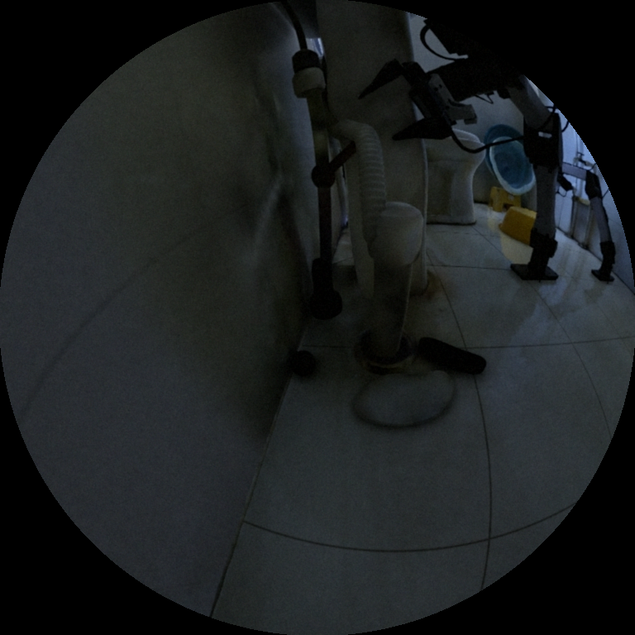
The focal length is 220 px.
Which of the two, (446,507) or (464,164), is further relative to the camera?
(464,164)

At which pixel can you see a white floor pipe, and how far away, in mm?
[393,234], 197 mm

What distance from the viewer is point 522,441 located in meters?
0.17

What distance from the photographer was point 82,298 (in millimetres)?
66

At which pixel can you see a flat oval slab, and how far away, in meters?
[419,395], 0.265 meters

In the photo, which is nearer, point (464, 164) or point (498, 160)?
point (464, 164)

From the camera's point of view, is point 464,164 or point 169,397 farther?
point 464,164

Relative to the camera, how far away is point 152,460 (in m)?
0.10

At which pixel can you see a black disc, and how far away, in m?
(298,360), 0.335 m

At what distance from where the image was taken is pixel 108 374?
0.08 m

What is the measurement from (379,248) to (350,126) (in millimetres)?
163

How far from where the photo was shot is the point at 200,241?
0.509ft

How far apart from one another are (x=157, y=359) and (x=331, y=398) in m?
0.24

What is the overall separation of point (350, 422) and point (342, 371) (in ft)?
0.28

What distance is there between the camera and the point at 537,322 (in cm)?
30.5

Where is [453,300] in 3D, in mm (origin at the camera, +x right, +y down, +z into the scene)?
(294, -37, 412)

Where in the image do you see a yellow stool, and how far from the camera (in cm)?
[496, 204], 92.6 cm

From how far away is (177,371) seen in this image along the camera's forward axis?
13.5cm

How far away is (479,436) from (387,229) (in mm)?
281

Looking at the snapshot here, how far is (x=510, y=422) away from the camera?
0.648 ft

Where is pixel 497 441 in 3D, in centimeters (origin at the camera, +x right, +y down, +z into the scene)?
(23.6, 16.3, 18.6)
